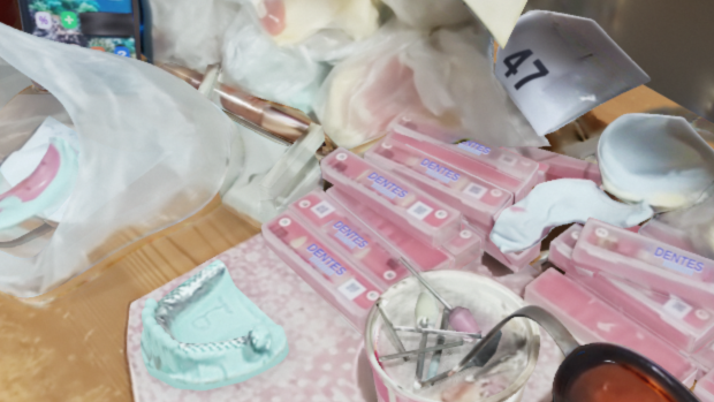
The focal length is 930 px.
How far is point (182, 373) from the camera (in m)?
0.454
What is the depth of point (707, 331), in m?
0.450
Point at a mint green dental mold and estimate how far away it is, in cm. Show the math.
Pixel: (210, 336)
Endpoints: (146, 369), (257, 306)
Span in pixels = √((257 − 146)² + (369 − 306)²) = 128 px
Actual span ≈ 6.4 cm
Depth = focal length × actual span ÷ span in pixels = 930 × 6.4 ÷ 128 = 46.5 cm
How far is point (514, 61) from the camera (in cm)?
54.6
